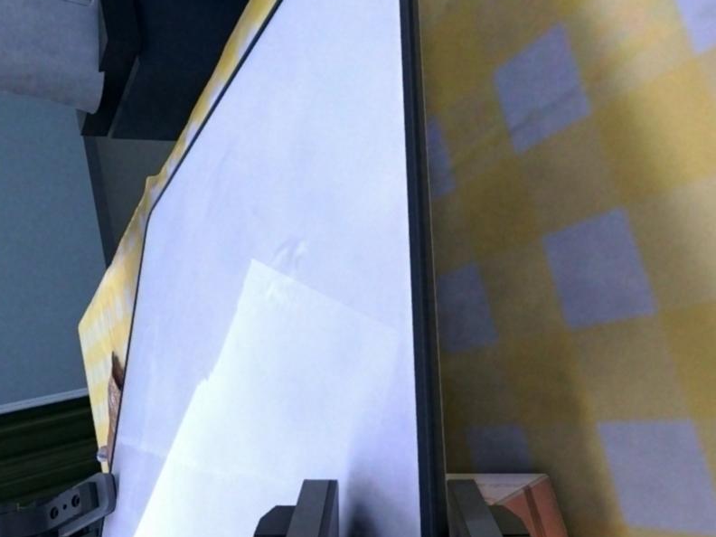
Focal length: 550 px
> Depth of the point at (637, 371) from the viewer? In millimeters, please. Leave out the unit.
145
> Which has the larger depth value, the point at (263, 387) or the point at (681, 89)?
point at (263, 387)
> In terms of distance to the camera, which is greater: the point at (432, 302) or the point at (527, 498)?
point at (527, 498)
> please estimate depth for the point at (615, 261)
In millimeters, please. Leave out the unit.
147
